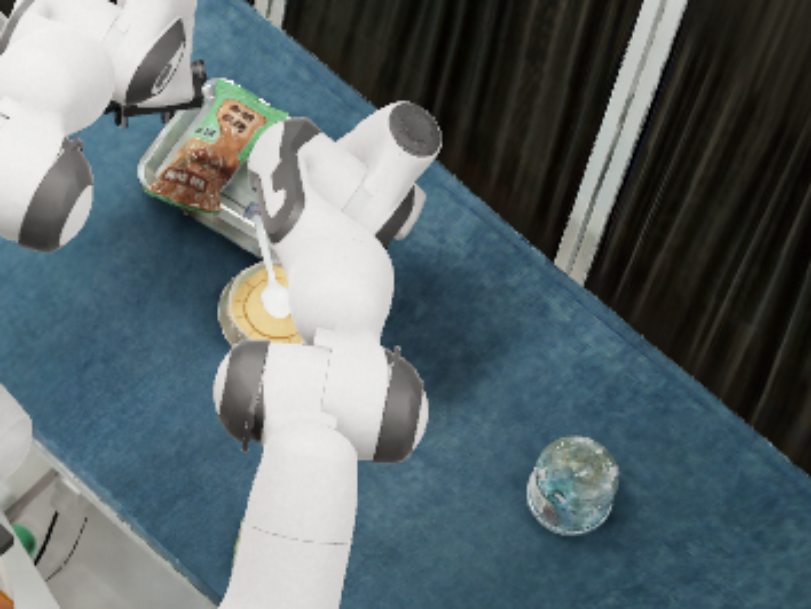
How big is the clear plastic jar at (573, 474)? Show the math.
True span ≈ 10.6 cm
Opposite edges: (573, 437), (573, 530)
Span in pixels = 530 - 437 = 93 px
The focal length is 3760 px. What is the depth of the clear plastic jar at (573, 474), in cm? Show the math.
Distance from the camera = focal length * true span / span in pixels = 3760 * 10.6 / 93 = 428.6 cm
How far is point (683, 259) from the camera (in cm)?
456.1
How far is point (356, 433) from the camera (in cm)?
382.2
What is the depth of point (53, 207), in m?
3.684
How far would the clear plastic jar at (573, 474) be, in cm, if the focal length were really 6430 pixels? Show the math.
Distance from the camera = focal length * true span / span in pixels = 6430 * 10.6 / 93 = 732.9 cm
